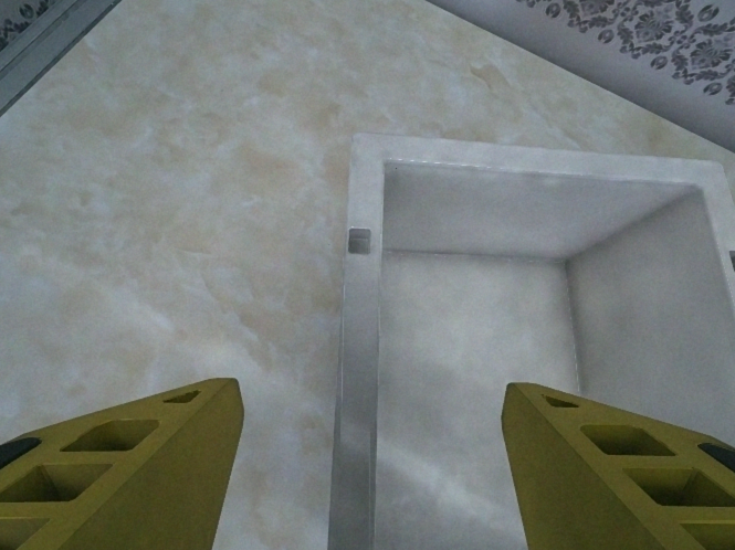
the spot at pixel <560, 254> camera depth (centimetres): 18.6
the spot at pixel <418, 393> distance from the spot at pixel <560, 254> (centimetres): 9.3
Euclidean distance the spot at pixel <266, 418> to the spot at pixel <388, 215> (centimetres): 22.5
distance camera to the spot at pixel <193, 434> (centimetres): 7.3
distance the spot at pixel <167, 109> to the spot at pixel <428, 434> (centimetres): 36.8
